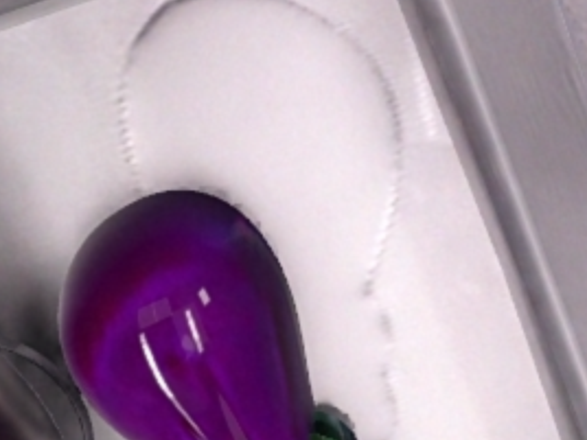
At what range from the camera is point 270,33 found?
0.855 feet

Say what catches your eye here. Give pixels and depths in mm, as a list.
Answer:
- purple eggplant (134, 318): 259 mm

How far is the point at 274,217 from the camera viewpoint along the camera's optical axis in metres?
0.273

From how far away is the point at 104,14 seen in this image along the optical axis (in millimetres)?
263

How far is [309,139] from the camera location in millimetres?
266

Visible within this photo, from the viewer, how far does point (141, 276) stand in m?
0.260

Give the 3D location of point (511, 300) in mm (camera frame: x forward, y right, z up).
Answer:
(273, 37, -14)

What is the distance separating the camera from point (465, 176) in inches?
10.44

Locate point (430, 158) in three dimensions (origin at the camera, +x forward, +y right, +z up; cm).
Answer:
(26.5, 2.2, 1.0)

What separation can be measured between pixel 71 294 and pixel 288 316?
0.036 metres

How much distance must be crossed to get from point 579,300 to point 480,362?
85mm

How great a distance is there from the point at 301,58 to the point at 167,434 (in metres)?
0.065

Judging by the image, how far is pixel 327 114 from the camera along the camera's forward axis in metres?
0.264

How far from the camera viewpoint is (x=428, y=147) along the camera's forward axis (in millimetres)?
264

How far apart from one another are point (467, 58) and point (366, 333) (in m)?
0.102
